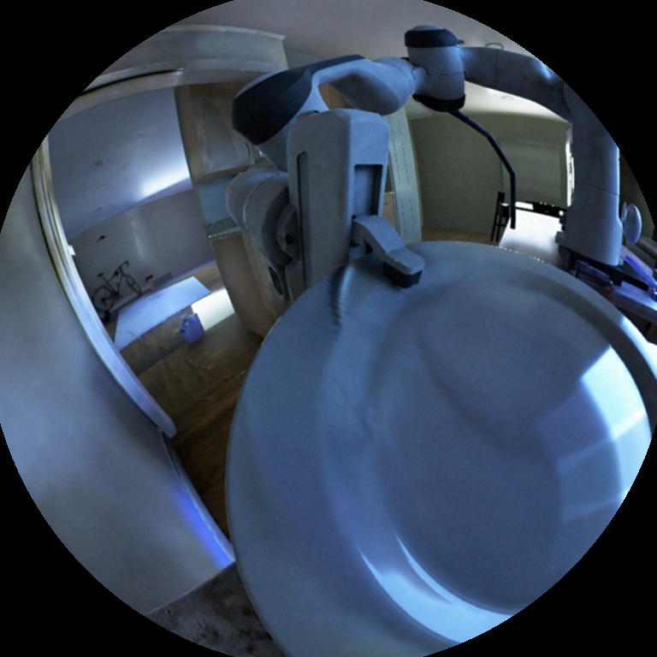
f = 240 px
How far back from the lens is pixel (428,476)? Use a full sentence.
Relative to the camera, pixel (428,476) sits at a depth of 2.4 inches.
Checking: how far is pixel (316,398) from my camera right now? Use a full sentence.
Seen from the camera, pixel (316,398) lies at a depth of 3.0 inches.
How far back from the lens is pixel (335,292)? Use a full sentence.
In camera coordinates, pixel (335,292) has a depth of 4.8 inches.
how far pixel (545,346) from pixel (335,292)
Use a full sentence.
In the real scene, pixel (545,346) and pixel (335,292) are separated by 4.9 inches, point to point.
